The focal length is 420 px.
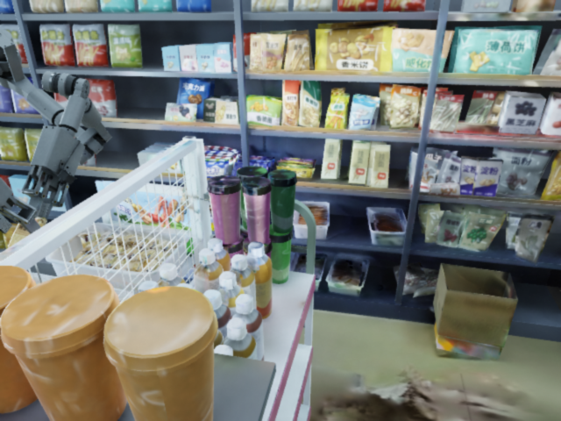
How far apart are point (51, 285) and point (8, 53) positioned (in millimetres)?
1151

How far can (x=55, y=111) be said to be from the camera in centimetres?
125.6

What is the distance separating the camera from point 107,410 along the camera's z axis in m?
0.364

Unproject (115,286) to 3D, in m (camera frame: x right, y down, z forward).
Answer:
(-0.409, 0.188, 1.046)

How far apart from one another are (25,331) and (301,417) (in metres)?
1.181

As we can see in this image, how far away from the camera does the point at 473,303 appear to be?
2.084 m

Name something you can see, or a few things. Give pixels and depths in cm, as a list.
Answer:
- cardboard box (489,303): 206.0 cm

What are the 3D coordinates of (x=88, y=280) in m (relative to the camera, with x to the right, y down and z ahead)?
(-0.167, 0.060, 0.366)

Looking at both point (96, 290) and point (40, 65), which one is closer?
point (96, 290)

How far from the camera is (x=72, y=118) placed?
0.954 meters

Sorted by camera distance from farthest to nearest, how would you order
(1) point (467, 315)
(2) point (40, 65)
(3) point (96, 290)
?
(2) point (40, 65) > (1) point (467, 315) > (3) point (96, 290)

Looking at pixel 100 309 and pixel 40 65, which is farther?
pixel 40 65

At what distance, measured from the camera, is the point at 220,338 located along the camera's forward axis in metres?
0.711

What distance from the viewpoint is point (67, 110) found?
95.7cm

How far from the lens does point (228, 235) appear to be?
0.986 m

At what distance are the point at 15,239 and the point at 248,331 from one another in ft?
1.746

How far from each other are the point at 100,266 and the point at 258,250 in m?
0.427

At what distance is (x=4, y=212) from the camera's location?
2.596 feet
